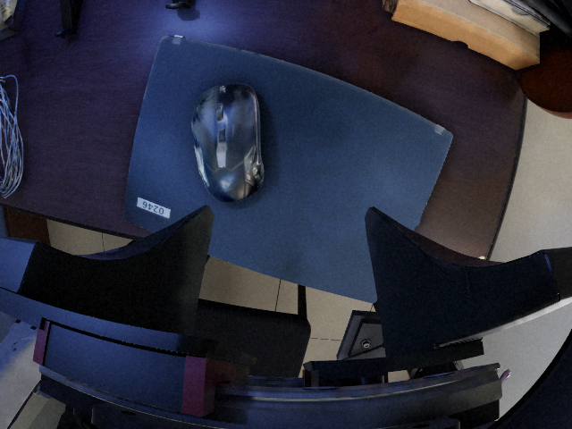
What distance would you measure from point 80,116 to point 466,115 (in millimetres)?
504

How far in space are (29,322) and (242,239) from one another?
0.28 m

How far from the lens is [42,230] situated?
113.0 cm

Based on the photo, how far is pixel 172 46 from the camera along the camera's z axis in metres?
0.24

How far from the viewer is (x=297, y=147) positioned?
278mm

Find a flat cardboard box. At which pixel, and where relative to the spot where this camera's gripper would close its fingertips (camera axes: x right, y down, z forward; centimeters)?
(463, 20), offset (18.4, -19.7, 5.0)

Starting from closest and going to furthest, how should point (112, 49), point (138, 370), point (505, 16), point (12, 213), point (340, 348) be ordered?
point (138, 370)
point (505, 16)
point (112, 49)
point (340, 348)
point (12, 213)

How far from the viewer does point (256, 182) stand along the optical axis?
10.75 inches

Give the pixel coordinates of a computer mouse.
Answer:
(237, 167)

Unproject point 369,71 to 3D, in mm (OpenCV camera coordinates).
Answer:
(92, -159, 267)

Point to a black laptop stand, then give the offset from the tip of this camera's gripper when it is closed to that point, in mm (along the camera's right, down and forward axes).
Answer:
(69, 22), offset (-299, -257, 83)

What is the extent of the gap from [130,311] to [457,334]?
0.10 meters

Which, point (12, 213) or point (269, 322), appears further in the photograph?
point (12, 213)

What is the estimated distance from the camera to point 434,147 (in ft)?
0.89

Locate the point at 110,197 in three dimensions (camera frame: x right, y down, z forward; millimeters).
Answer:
(-238, -22, 322)

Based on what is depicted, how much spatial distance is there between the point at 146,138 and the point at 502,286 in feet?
1.08

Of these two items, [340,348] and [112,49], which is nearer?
[112,49]

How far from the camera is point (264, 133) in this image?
0.28 m

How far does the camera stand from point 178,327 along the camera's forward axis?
0.11m

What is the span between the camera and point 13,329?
0.19m
